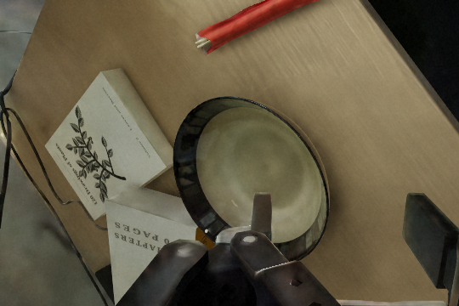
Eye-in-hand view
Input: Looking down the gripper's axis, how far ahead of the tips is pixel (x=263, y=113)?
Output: 25.0 centimetres
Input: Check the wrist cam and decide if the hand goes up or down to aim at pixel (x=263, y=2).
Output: Up
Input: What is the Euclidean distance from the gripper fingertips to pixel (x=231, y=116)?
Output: 28.5 centimetres
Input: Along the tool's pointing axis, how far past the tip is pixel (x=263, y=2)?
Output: 27.1 centimetres
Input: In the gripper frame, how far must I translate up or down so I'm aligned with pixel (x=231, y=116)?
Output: 1.6 centimetres down
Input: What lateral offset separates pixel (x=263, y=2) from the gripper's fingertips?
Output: 3.5 centimetres to the left
